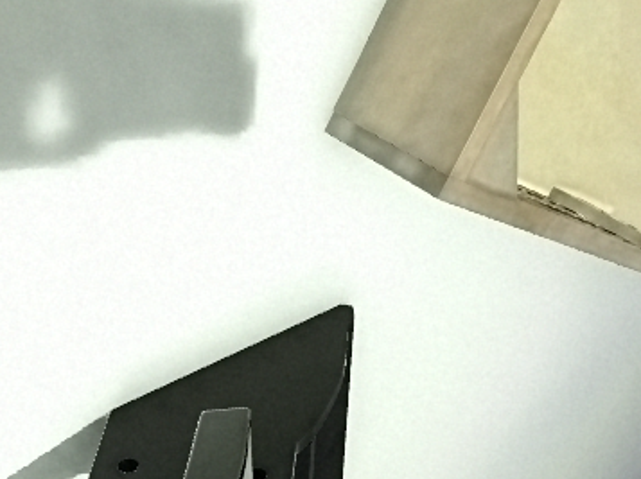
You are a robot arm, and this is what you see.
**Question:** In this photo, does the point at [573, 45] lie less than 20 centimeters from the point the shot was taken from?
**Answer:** No.

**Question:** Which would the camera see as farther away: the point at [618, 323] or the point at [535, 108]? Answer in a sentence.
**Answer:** Seen from the camera, of the point at [618, 323] and the point at [535, 108] the further one is the point at [618, 323].

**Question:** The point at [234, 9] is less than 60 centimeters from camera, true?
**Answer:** Yes.

